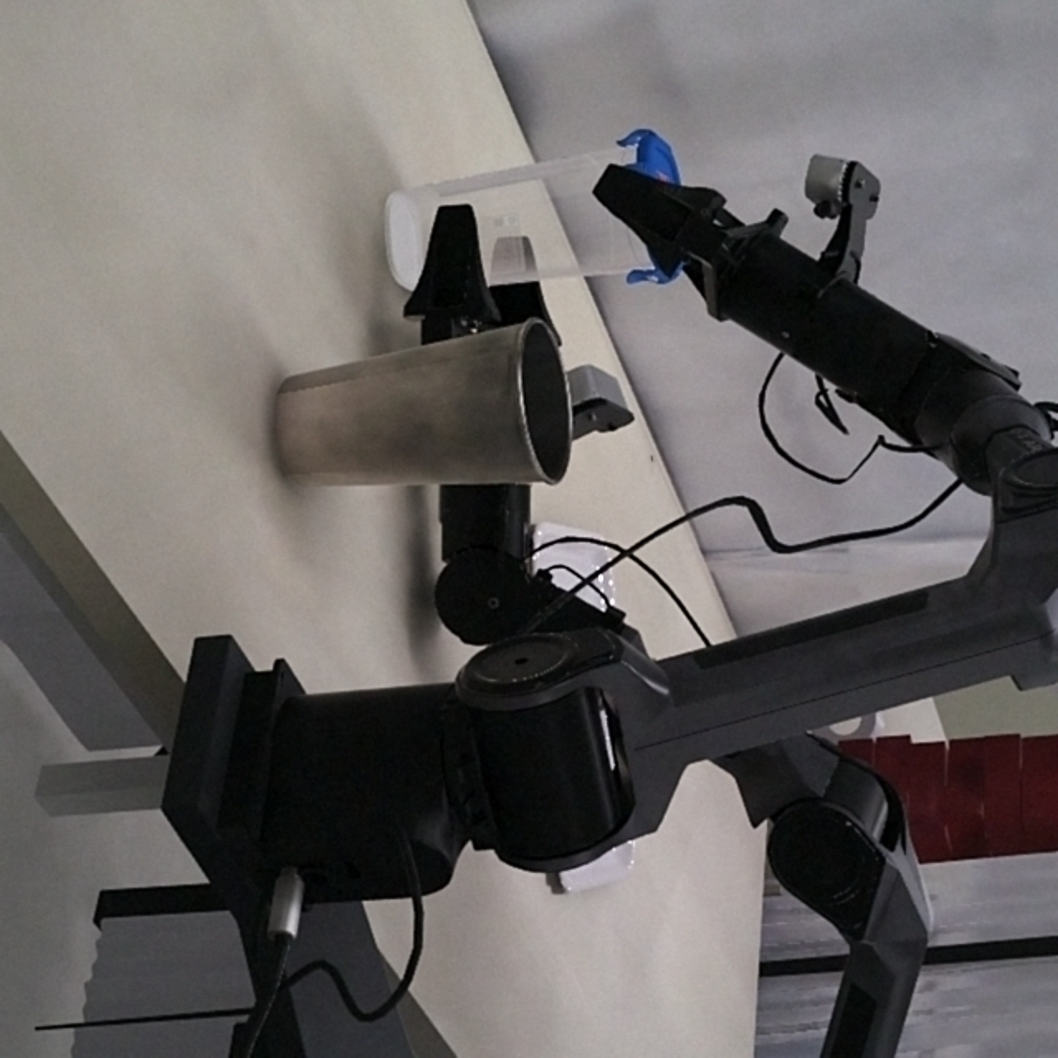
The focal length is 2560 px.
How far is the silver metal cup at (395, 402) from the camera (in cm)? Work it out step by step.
Physical size ≈ 16.1 cm
Endpoints: (274, 403), (570, 401)
Apparent size = sqrt((570 - 274)^2 + (403 - 401)^2) = 296 px
Distance from the camera = focal length * physical size / apparent size = 2560 * 16.1 / 296 = 139.2 cm
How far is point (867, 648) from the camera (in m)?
1.17
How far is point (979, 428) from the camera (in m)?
1.39
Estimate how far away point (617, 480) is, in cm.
202.3
